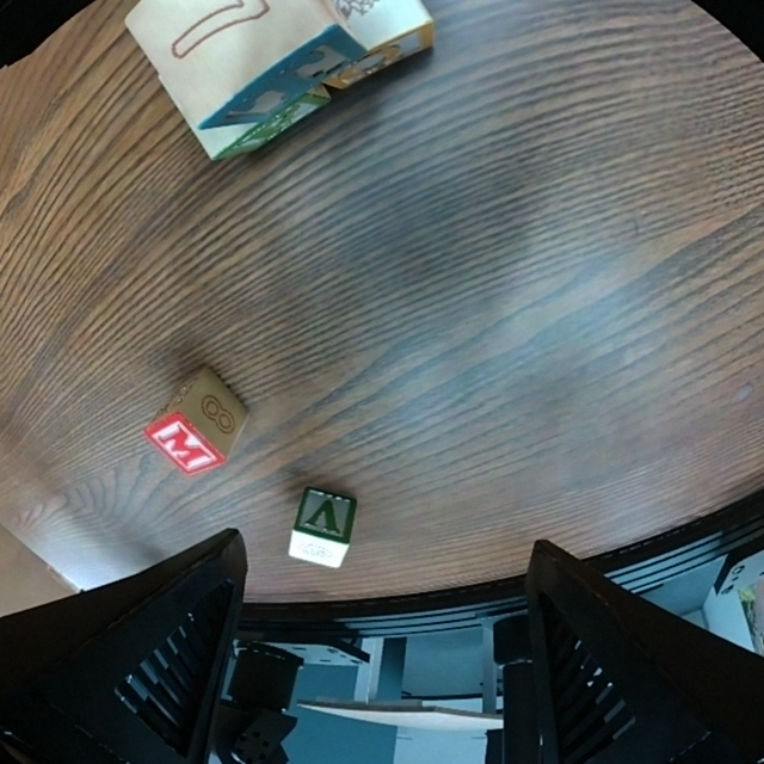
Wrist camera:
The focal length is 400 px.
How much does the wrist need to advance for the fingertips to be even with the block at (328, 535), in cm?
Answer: around 7.2 cm
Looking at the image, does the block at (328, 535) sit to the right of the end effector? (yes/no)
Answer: no
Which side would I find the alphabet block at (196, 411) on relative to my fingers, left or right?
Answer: left
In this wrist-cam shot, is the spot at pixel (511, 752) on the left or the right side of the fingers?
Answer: right
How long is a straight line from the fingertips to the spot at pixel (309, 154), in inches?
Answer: around 4.6 in
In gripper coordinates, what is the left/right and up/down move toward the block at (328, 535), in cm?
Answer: 3.0 cm left, 5.9 cm down
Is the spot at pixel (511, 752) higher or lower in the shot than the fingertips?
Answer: lower
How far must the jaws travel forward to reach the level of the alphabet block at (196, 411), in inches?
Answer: around 2.2 in
